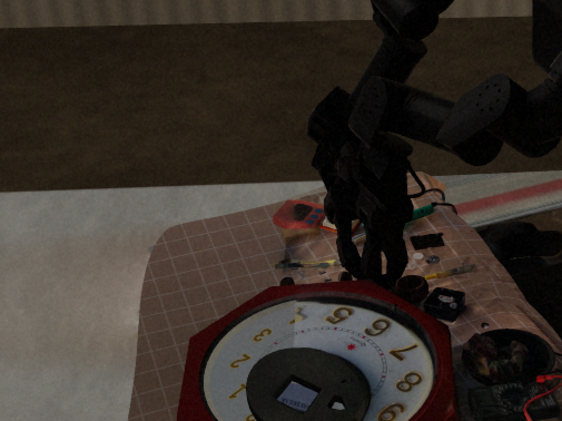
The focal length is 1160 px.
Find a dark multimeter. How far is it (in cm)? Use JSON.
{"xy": [495, 414], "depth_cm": 173.5}
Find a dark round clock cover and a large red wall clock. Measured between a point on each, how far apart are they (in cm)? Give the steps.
Dark round clock cover: pixel (354, 388), depth: about 173.1 cm
Large red wall clock: pixel (219, 370), depth: about 178.8 cm
Gap in the image plane: about 21.3 cm
Depth gap = 178.8 - 173.1 = 5.7 cm
Distance = sqrt(gap in the image plane^2 + depth gap^2) = sqrt(21.3^2 + 5.7^2) = 22.0 cm
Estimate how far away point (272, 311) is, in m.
1.890
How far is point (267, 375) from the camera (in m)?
1.745
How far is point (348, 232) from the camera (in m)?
2.051
